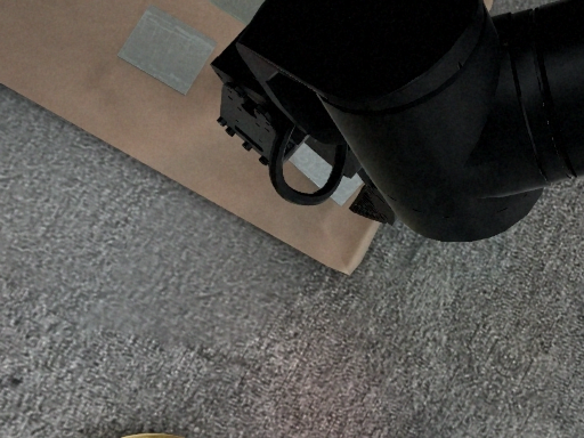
farther from camera: the spot at pixel <277, 108> or the glass tile seen at <163, 54>?
Answer:
The glass tile seen at <163, 54>.
Estimate how far from the lens the spot at pixel <212, 106> is.
Answer:
33.8in.
Guess how far the spot at pixel <473, 111> is from the lens.
Answer:
19.3in.
Check: the spot at pixel <91, 1> nearer than 80in to camera?
Answer:
Yes.
In this picture, how far from the camera is the spot at pixel <357, 99>?
Answer:
18.7in.
Estimate the real-world distance between the glass tile seen at <163, 54> and the spot at pixel <91, 1>.
Answer:
2.5in.
